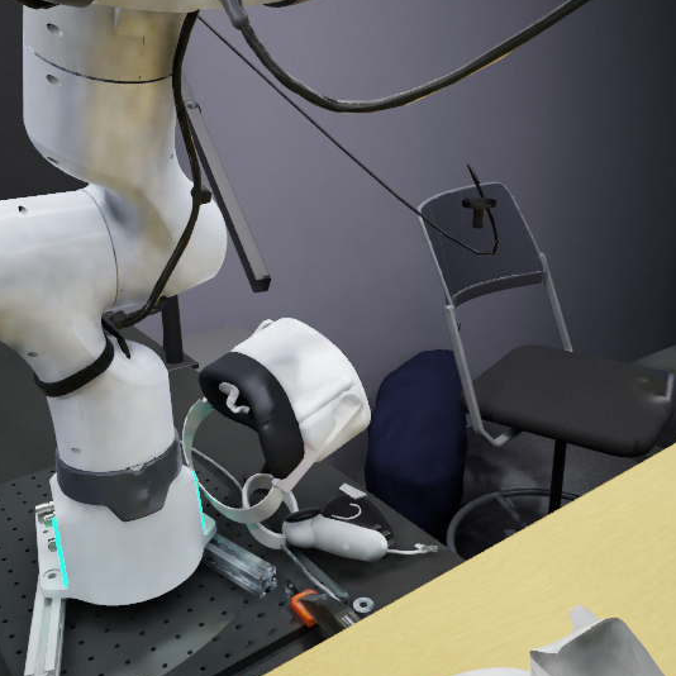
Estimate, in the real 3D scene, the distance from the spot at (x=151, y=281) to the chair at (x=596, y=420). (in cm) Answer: 117.9 cm
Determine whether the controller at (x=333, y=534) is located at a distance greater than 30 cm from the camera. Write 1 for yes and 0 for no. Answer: 1
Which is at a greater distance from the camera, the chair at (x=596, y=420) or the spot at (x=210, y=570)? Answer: the chair at (x=596, y=420)
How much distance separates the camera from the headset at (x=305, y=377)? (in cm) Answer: 79.0 cm
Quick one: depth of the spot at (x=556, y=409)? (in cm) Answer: 161.9 cm
